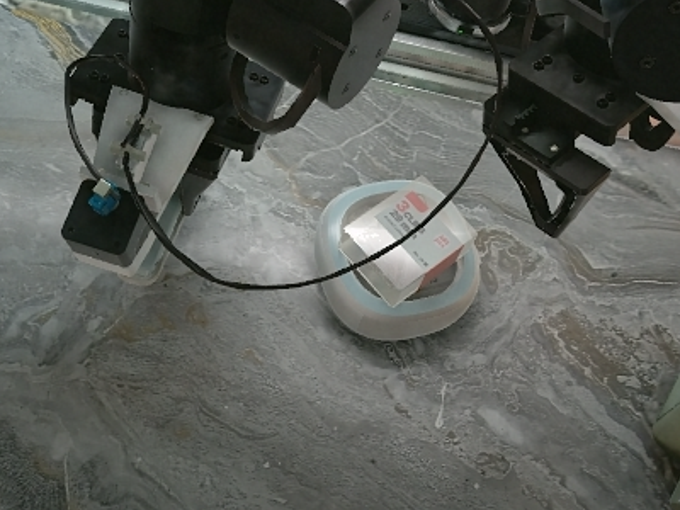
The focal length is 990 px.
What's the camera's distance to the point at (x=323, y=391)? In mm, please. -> It's 607 millimetres away.
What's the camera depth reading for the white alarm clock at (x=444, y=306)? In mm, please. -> The white alarm clock at (x=444, y=306) sits about 610 millimetres away.
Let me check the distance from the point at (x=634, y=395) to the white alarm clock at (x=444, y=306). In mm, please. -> Approximately 143 millimetres.
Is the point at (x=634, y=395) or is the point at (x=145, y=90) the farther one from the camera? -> The point at (x=634, y=395), I'd say.
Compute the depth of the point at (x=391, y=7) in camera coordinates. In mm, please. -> The point at (x=391, y=7) sits about 443 millimetres away.
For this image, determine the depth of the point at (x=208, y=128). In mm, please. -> Roughly 507 millimetres.
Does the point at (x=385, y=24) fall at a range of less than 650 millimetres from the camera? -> yes
